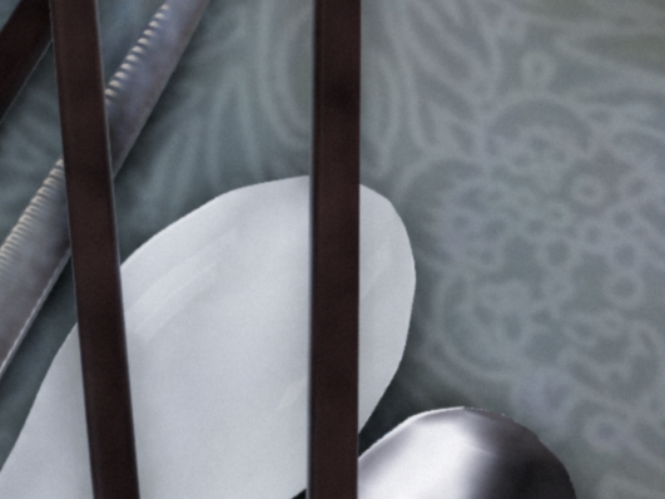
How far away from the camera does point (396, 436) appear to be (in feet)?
0.391

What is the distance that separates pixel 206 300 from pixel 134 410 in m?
0.019

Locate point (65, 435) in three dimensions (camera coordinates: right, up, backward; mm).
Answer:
(-38, -26, -121)

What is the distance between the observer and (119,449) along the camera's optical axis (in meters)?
0.112

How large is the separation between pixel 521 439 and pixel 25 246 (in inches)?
3.17

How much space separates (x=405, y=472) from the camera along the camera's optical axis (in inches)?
4.82

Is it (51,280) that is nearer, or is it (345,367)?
(345,367)

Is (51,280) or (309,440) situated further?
(51,280)

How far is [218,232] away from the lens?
128 mm

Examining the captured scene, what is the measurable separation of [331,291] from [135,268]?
0.098 ft

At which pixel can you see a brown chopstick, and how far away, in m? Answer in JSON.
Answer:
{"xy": [336, 112], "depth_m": 0.119}

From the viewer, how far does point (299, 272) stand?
0.432 feet

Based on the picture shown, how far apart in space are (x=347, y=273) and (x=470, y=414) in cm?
2.7

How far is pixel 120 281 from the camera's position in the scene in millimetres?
118

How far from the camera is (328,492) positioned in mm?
109

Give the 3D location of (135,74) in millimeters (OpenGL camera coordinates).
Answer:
(-33, 29, -143)

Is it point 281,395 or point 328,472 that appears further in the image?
point 281,395

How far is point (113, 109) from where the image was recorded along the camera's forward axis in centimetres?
14.1
